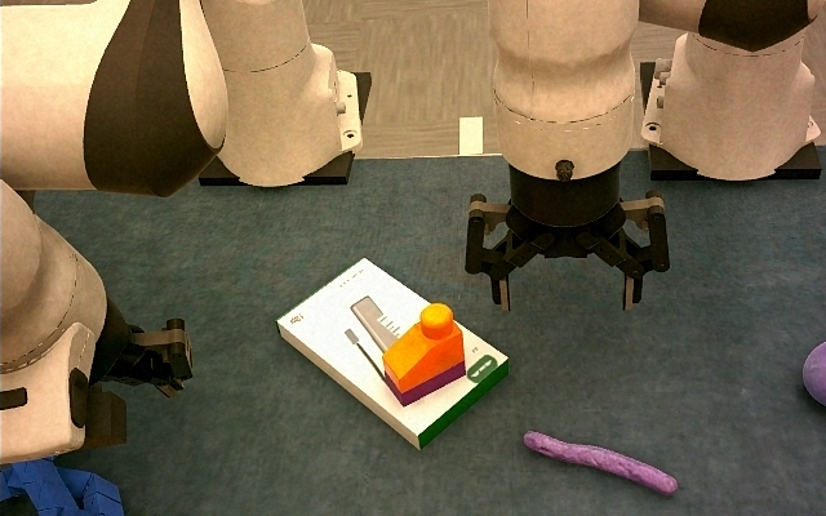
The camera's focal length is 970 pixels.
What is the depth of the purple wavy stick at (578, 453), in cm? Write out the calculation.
Physical size ≈ 12.7 cm
Endpoints: (524, 435), (677, 486)
Size in the image = √((677 − 524)² + (486 − 435)²) = 161 px
Distance = focal length × physical size ÷ size in the image = 970 × 12.7 ÷ 161 = 76.5 cm
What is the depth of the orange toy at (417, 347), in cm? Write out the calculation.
Physical size ≈ 7.4 cm
Endpoints: (383, 367), (457, 326)
Size in the image = √((457 − 383)² + (367 − 326)²) = 85 px
Distance = focal length × physical size ÷ size in the image = 970 × 7.4 ÷ 85 = 84.4 cm
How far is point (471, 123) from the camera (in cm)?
119.8
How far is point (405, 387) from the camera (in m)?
0.811
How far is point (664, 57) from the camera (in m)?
2.489
